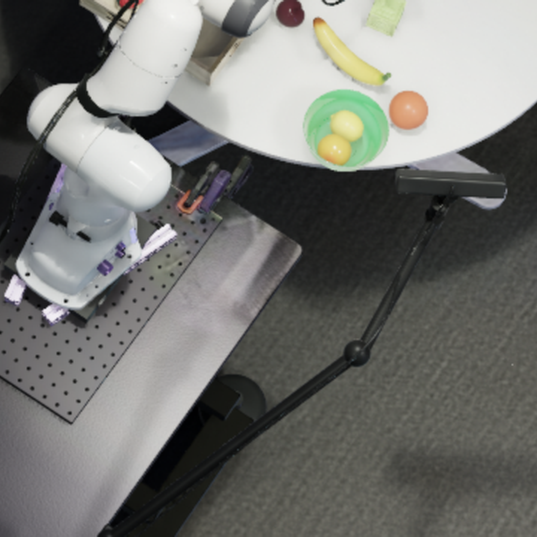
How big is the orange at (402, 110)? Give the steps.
Physical size ≈ 7.1 cm
Edge pixels: (388, 110), (427, 110)
Size in pixels = 427 - 388 = 39 px
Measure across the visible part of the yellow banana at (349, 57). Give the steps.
Physical size ≈ 16.6 cm
Edge pixels: (313, 29), (382, 84)
Size in pixels = sqrt((382 - 313)^2 + (84 - 29)^2) = 88 px
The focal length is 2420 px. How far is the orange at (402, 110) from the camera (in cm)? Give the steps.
Distance from the camera = focal length * physical size / size in pixels = 2420 * 7.1 / 39 = 440.6 cm
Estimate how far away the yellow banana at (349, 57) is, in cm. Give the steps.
Distance from the camera = focal length * physical size / size in pixels = 2420 * 16.6 / 88 = 456.5 cm
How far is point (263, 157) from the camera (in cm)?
513.9
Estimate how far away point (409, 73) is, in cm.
443.4
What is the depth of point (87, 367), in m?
4.090
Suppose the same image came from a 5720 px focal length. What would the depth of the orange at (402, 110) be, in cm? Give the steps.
Distance from the camera = focal length * physical size / size in pixels = 5720 * 7.1 / 39 = 1041.3 cm
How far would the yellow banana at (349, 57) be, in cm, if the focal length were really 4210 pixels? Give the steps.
Distance from the camera = focal length * physical size / size in pixels = 4210 * 16.6 / 88 = 794.2 cm
